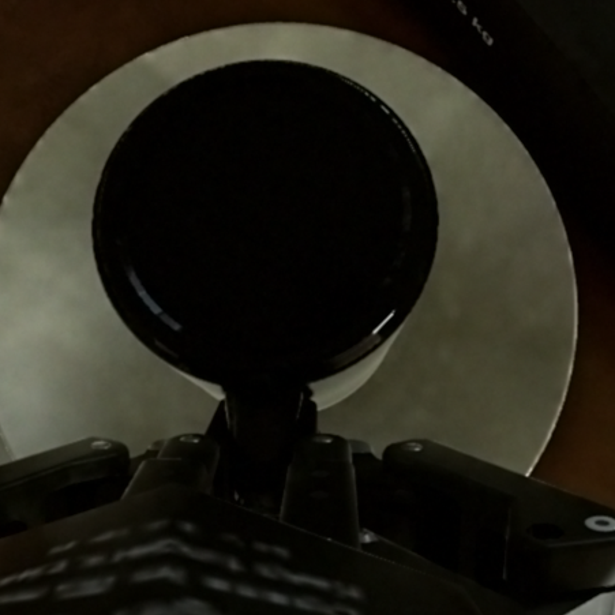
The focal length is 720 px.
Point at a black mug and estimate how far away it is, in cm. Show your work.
Pixel: (247, 276)
Endpoints: (171, 367), (360, 84)
Apparent span = √((360 - 171)² + (367 - 84)²) = 340 px
Actual span ≈ 7.9 cm
Depth = focal length · actual span / apparent span = 720 · 7.9 / 340 = 16.7 cm
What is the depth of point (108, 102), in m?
0.268
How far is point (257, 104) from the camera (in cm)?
16.6
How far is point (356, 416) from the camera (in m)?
0.263
